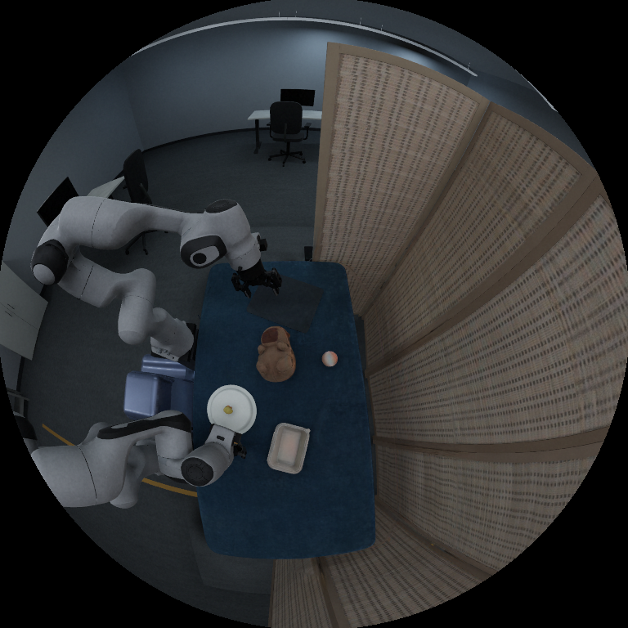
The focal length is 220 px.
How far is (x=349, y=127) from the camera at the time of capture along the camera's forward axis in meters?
0.523

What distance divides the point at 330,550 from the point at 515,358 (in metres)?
0.963

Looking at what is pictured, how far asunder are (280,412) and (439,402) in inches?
24.94

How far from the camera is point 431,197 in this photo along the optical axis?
0.748 meters

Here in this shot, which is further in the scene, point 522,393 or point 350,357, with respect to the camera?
point 350,357

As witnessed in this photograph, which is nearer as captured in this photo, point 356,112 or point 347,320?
point 356,112

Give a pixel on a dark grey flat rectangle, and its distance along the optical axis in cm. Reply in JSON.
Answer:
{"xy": [262, 304], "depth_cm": 95.8}

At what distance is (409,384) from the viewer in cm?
97.1

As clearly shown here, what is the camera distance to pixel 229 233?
0.427 m

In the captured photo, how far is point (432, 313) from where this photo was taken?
805 mm

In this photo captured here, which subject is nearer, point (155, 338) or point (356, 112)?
point (356, 112)

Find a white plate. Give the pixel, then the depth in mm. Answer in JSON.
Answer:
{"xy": [246, 402], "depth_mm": 752}

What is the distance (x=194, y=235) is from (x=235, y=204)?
114mm

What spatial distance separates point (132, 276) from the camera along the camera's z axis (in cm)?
48.6

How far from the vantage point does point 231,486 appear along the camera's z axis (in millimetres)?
608

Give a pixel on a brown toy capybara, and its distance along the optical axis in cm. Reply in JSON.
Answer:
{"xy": [273, 352], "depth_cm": 74.7}

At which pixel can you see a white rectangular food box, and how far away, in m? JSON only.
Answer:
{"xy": [287, 454], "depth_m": 0.694}

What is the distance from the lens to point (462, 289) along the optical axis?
0.625 m

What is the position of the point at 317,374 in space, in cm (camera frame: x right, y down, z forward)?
(1.5, 24.0, 84.8)

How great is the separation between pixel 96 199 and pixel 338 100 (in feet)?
2.273

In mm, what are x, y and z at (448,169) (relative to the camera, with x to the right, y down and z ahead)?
(525, -563, 606)
